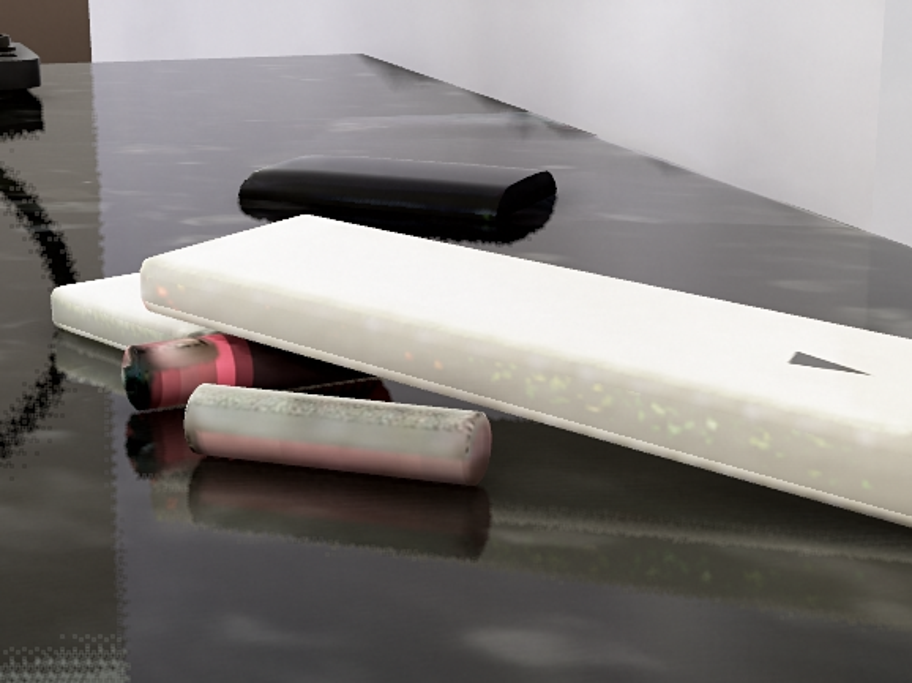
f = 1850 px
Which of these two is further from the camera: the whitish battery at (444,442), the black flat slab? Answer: the black flat slab
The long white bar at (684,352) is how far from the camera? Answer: 26.3 cm
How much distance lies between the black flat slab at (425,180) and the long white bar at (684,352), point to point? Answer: 19.9 cm
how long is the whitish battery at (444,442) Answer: 4.4 cm
